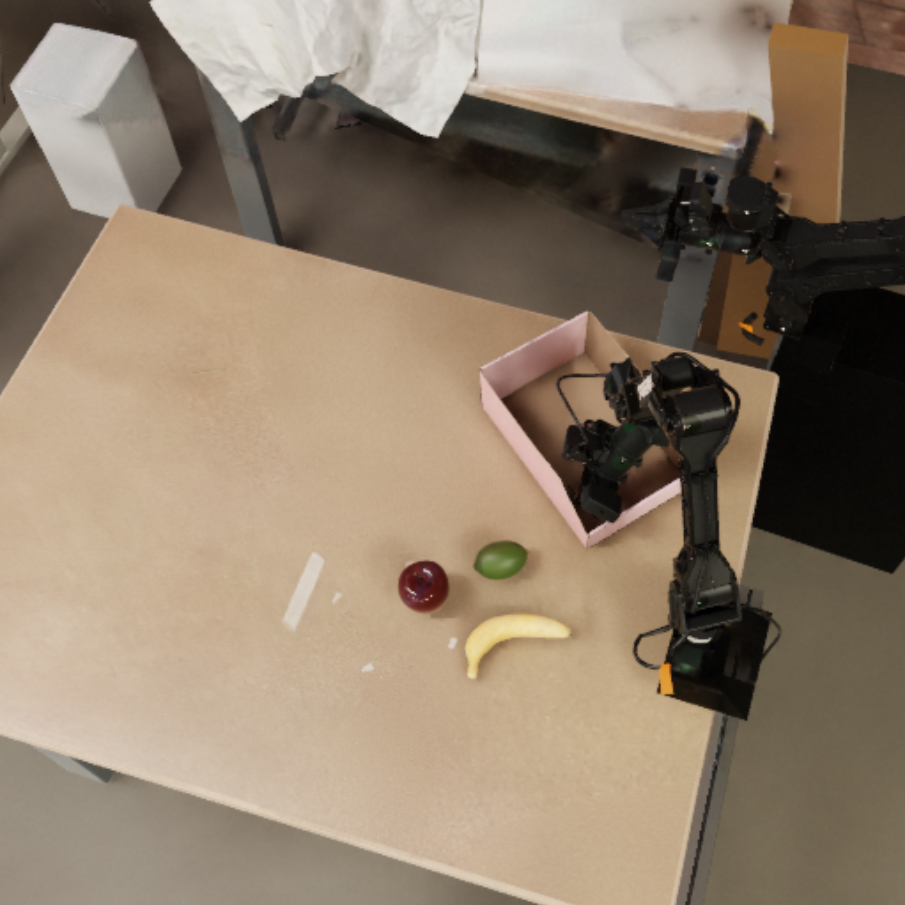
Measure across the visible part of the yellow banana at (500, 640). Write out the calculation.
Physical span ≈ 13.2 cm
Edge pixels: (467, 655), (551, 618)
Span in pixels = √((551 − 467)² + (655 − 618)²) = 92 px
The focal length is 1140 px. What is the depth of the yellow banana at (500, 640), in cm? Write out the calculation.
Depth = focal length × physical span ÷ span in pixels = 1140 × 13.2 ÷ 92 = 163.6 cm
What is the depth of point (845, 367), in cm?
197.8
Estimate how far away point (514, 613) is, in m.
1.699
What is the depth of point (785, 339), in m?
1.920
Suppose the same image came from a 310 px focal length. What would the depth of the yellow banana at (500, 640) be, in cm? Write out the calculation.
Depth = focal length × physical span ÷ span in pixels = 310 × 13.2 ÷ 92 = 44.5 cm
